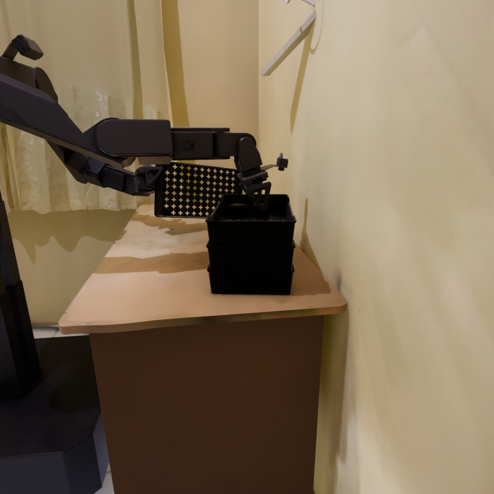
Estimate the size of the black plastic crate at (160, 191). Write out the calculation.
Actual span ≈ 32.6 cm
Opposite edges: (154, 189), (242, 192)
Apparent span = √((242 - 154)² + (192 - 189)²) = 88 px
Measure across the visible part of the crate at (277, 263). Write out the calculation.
Actual span ≈ 18.3 cm
Opposite edges: (208, 255), (293, 255)
Apparent span = 293 - 208 = 85 px
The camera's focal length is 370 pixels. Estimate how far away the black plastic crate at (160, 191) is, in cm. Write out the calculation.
Depth = focal length · actual span / apparent span = 370 · 32.6 / 88 = 137.1 cm
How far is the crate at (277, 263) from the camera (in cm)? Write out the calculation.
Depth = focal length · actual span / apparent span = 370 · 18.3 / 85 = 79.7 cm
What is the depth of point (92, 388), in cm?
123.5
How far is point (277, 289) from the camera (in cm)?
82.3
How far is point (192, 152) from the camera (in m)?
0.917
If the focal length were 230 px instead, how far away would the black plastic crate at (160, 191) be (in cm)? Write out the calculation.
Depth = focal length · actual span / apparent span = 230 · 32.6 / 88 = 85.2 cm
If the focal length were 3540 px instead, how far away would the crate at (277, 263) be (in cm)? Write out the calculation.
Depth = focal length · actual span / apparent span = 3540 · 18.3 / 85 = 762.1 cm
